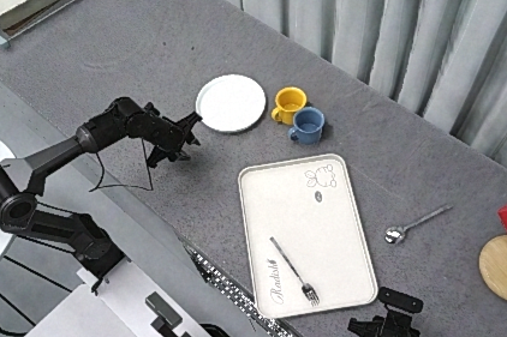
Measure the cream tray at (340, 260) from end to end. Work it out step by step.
Actual size ≈ 37.1 cm
Edge pixels: (294, 159), (319, 311)
Size in the image = sqrt((319 - 294)^2 + (311 - 159)^2) = 154 px
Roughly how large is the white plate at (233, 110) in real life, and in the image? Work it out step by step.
Actual size ≈ 17.9 cm
Edge pixels: (196, 104), (264, 104)
Size in the image = 264 - 196 = 68 px
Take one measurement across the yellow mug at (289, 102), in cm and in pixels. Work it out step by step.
Actual size ≈ 9.0 cm
Edge pixels: (284, 122), (294, 87)
Size in the image = sqrt((294 - 284)^2 + (122 - 87)^2) = 36 px
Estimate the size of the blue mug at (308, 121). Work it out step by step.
Actual size ≈ 9.0 cm
Edge pixels: (301, 143), (313, 108)
Size in the image = sqrt((313 - 301)^2 + (143 - 108)^2) = 37 px
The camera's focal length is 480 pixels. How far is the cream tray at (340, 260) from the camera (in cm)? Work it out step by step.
Depth = focal length * actual size / size in the image = 480 * 37.1 / 154 = 115.6 cm
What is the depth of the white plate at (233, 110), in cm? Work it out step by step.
Depth = focal length * actual size / size in the image = 480 * 17.9 / 68 = 126.4 cm
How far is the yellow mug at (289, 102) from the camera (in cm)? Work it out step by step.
Depth = focal length * actual size / size in the image = 480 * 9.0 / 36 = 120.0 cm
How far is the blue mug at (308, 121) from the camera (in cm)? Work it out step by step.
Depth = focal length * actual size / size in the image = 480 * 9.0 / 37 = 116.8 cm
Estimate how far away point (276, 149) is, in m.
1.20
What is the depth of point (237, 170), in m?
1.18
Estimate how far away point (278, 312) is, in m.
1.01
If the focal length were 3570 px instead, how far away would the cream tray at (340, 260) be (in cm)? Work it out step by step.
Depth = focal length * actual size / size in the image = 3570 * 37.1 / 154 = 860.0 cm
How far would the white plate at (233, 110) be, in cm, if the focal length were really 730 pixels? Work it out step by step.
Depth = focal length * actual size / size in the image = 730 * 17.9 / 68 = 192.2 cm
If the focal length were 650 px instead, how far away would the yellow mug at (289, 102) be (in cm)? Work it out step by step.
Depth = focal length * actual size / size in the image = 650 * 9.0 / 36 = 162.5 cm
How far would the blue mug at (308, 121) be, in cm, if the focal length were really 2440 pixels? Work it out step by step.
Depth = focal length * actual size / size in the image = 2440 * 9.0 / 37 = 593.5 cm
